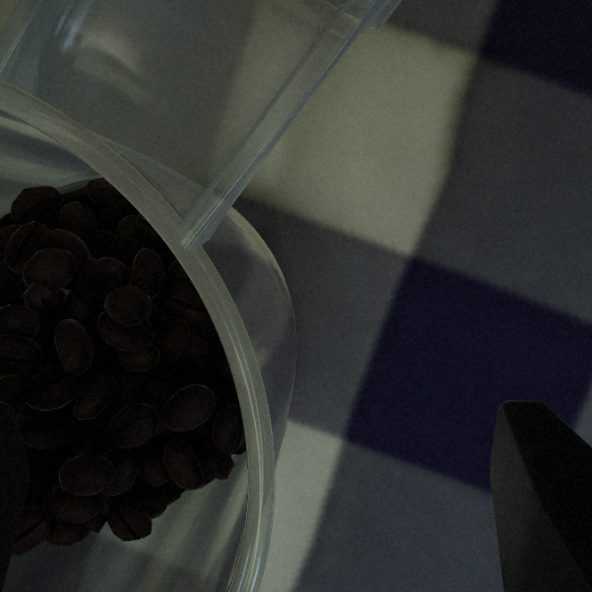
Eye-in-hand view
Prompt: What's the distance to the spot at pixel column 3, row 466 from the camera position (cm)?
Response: About 7.7 cm

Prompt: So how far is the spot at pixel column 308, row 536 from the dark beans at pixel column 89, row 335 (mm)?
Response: About 64 mm

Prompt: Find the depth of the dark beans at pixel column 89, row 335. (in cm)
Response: About 14.1 cm

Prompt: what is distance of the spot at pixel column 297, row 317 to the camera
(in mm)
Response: About 163 mm

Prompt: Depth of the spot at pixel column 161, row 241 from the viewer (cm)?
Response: About 14.7 cm

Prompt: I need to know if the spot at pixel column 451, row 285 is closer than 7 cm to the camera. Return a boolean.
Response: False

